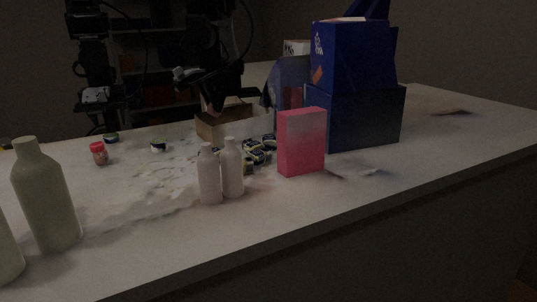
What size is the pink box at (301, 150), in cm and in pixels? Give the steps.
Real size ≈ 13.9 cm
Endpoints: (301, 108), (302, 174)
Size in pixels = sqrt((302 - 301)^2 + (174 - 108)^2) = 66 px
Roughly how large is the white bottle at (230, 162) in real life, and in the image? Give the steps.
Real size ≈ 11.6 cm
Endpoints: (229, 136), (233, 197)
Size in pixels = sqrt((233 - 229)^2 + (197 - 136)^2) = 61 px
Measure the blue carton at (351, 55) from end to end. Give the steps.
Real size ≈ 18.4 cm
Endpoints: (309, 58), (393, 54)
Size in pixels = sqrt((393 - 309)^2 + (58 - 54)^2) = 84 px
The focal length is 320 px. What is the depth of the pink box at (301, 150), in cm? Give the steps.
Distance from the camera = focal length * real size / size in pixels = 320 * 13.9 / 66 = 67.4 cm
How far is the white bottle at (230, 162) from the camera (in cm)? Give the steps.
Distance from the camera = focal length * real size / size in pixels = 320 * 11.6 / 61 = 60.9 cm
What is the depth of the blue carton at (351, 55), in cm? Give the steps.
Distance from the camera = focal length * real size / size in pixels = 320 * 18.4 / 84 = 70.1 cm
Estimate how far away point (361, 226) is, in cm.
61.4
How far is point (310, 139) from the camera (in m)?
0.63
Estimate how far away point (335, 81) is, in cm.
66.7
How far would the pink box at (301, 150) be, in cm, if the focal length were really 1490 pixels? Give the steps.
Distance from the camera = focal length * real size / size in pixels = 1490 * 13.9 / 66 = 313.8 cm
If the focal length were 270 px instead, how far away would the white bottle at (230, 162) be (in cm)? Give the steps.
Distance from the camera = focal length * real size / size in pixels = 270 * 11.6 / 61 = 51.3 cm
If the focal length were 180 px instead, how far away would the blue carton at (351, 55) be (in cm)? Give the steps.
Distance from the camera = focal length * real size / size in pixels = 180 * 18.4 / 84 = 39.4 cm
